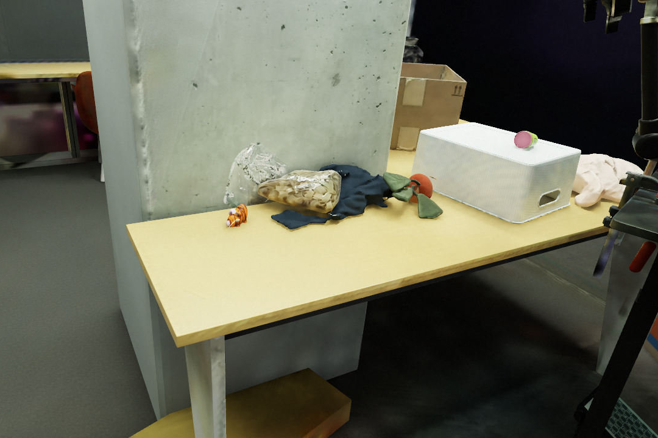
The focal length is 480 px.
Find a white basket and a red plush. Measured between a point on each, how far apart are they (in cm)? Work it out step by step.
White basket: at (493, 162), depth ≈ 125.4 cm
Red plush: at (417, 185), depth ≈ 130.9 cm
Gap across the image ≈ 19.2 cm
Depth gap = 130.9 - 125.4 = 5.5 cm
Total distance = sqrt(gap across the image^2 + depth gap^2) = sqrt(19.2^2 + 5.5^2) = 20.0 cm
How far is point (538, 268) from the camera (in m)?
2.56
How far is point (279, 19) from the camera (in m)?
1.12
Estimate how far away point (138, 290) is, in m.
1.45
